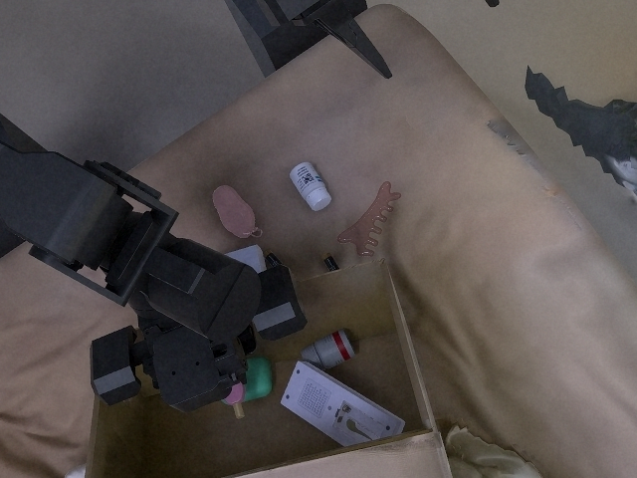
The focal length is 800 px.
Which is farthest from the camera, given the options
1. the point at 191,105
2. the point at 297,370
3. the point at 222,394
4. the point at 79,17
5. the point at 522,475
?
the point at 79,17

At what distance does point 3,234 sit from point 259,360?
0.395 m

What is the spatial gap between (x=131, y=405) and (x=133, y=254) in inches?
11.62

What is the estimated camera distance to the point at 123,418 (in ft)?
2.491

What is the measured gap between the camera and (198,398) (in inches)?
23.78

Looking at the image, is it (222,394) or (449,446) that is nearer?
(222,394)

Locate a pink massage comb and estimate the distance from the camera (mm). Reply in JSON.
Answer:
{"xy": [350, 234], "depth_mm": 837}

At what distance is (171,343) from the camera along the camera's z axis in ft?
2.030

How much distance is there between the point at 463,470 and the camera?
0.710m

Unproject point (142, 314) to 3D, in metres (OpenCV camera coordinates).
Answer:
(-0.136, 0.058, 0.616)

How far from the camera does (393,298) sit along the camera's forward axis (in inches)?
27.53

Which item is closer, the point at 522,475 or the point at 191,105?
the point at 522,475

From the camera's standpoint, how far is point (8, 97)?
1.547m

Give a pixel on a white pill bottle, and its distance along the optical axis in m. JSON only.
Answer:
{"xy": [301, 176], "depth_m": 0.849}

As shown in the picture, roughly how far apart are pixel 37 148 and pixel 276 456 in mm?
574

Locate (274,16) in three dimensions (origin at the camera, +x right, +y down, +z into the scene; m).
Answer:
(-0.029, -0.146, 0.526)

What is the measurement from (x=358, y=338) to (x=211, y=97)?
777mm

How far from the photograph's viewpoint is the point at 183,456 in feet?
2.508

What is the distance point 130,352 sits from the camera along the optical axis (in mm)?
670

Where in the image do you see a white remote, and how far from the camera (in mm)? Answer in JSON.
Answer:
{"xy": [313, 391], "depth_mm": 743}
